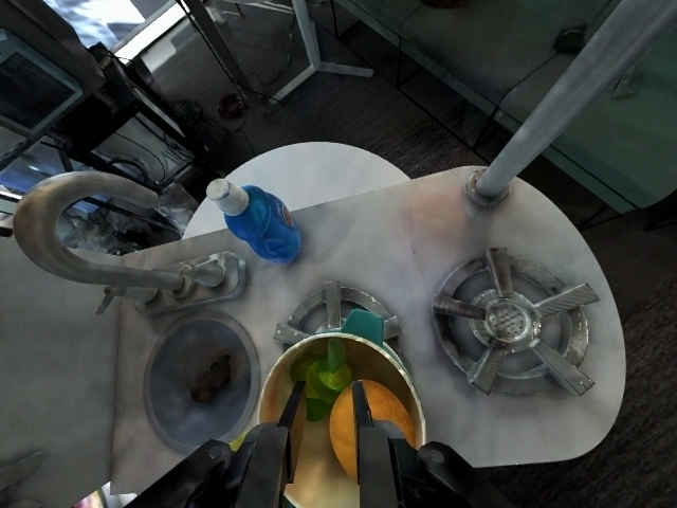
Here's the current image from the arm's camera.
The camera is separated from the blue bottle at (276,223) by 21 centimetres.
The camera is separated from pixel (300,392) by 11 centimetres.
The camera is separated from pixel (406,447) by 8 centimetres.
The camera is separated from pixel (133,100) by 110 centimetres.
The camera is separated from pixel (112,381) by 29 centimetres.
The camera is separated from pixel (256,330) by 27 centimetres.
